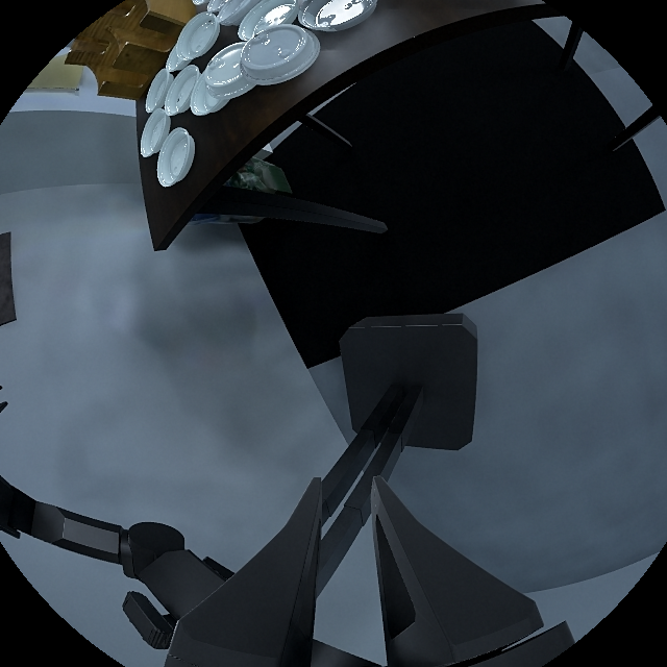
**Question:** i need the depth for the white cup lid located at (178,167)
(Unit: meters)
**Answer:** 0.297 m.

**Question:** i need the depth for pixel (296,144)
(Unit: meters)
**Answer:** 1.278 m.

**Question:** i need the depth for pixel (125,556)
(Unit: meters)
**Answer:** 0.274 m.

